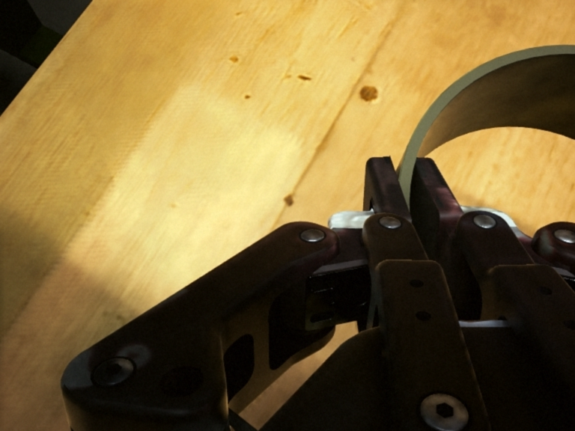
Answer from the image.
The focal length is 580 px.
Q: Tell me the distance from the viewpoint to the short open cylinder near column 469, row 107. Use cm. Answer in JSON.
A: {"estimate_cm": 17.8}
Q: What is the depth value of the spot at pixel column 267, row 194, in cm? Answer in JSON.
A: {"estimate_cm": 27.1}
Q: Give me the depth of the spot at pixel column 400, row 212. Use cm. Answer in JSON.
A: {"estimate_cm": 13.4}
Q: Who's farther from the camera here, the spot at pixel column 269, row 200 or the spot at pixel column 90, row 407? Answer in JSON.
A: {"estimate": "spot at pixel column 269, row 200"}
